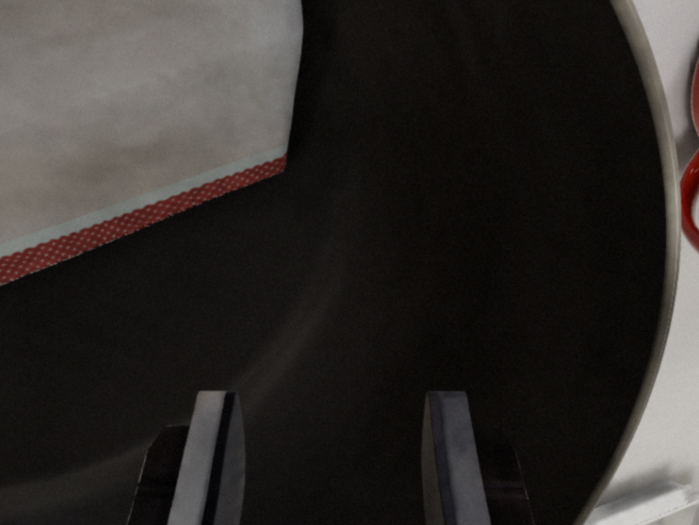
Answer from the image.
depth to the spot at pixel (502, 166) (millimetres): 177
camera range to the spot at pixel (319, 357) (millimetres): 248
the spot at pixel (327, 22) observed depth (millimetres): 194
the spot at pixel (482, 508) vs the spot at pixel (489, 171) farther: spot at pixel (489, 171)
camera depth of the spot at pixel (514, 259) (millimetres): 183
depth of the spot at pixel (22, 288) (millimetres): 208
